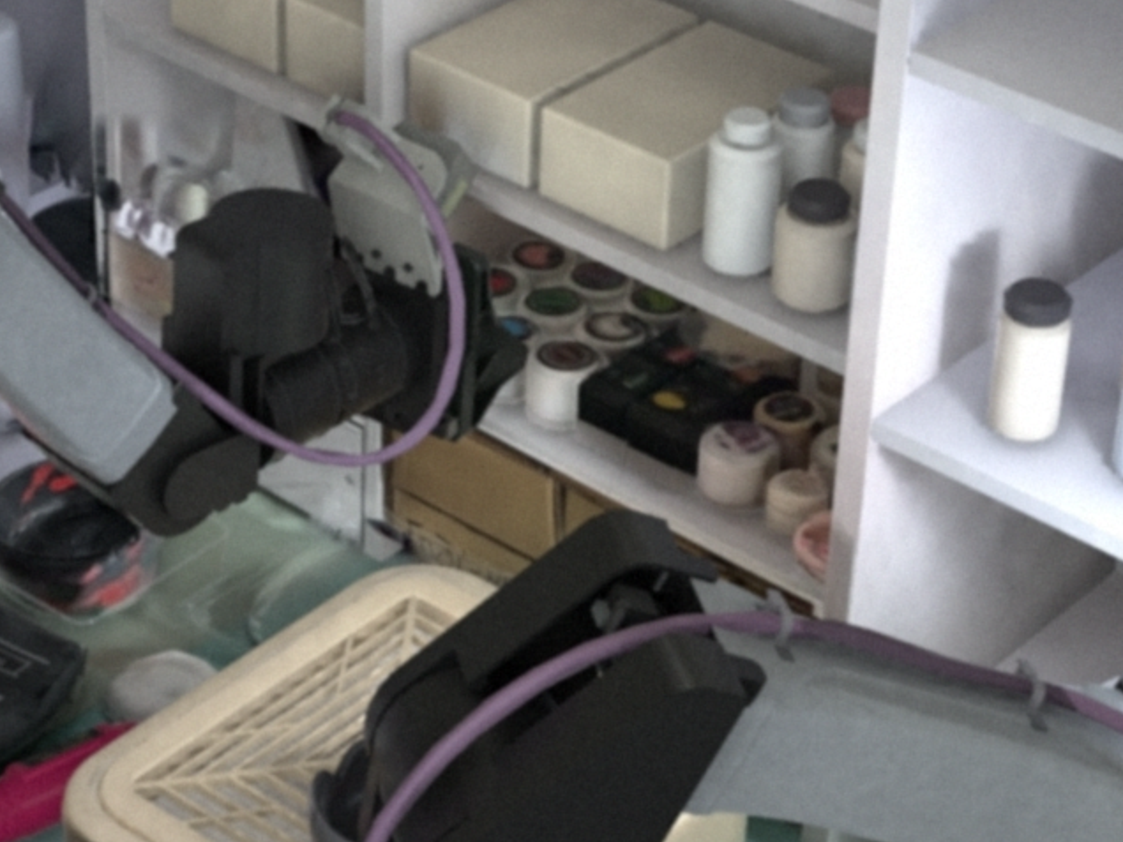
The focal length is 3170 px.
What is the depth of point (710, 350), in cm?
164.8
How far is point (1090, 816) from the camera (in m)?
1.002
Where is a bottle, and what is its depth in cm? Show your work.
Location: (811, 203)
Endpoints: (810, 312), (821, 178)
Apparent size = sqrt((821 - 810)^2 + (312 - 178)^2) = 134 px
Real size ≈ 6.2 cm
Distance = focal length * real size / apparent size = 3170 * 6.2 / 134 = 146.7 cm
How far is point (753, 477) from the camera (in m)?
1.571
